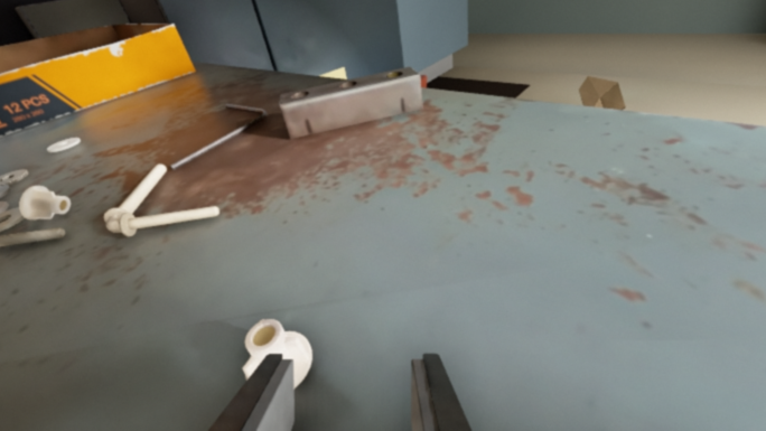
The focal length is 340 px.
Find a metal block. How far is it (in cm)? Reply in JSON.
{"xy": [320, 106], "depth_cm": 28.3}
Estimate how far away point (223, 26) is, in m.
1.395
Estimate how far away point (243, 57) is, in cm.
149.1
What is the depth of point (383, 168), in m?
0.231
